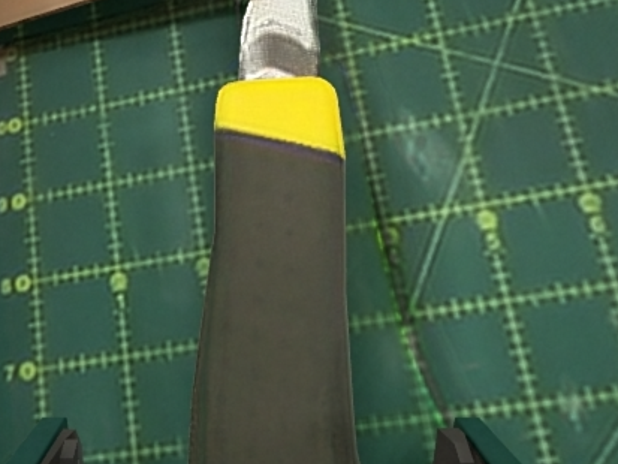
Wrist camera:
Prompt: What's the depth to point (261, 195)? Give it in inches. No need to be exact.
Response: 4 in

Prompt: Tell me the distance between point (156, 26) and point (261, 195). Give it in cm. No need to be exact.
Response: 8 cm

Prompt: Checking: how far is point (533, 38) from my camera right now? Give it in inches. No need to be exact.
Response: 5 in

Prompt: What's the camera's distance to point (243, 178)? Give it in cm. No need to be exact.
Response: 10 cm

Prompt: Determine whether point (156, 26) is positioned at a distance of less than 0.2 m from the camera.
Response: Yes

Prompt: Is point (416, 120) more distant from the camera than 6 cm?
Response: Yes

